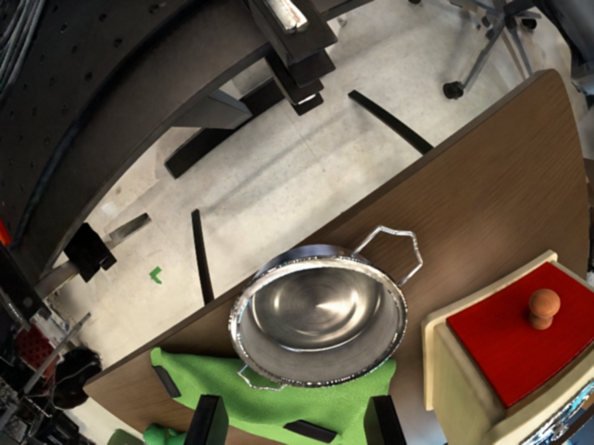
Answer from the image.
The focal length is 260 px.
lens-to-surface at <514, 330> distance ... 117 mm.
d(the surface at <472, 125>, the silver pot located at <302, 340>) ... 183 mm.
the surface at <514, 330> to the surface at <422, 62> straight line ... 916 mm.
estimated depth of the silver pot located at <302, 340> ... 170 mm.
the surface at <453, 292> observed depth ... 162 mm.
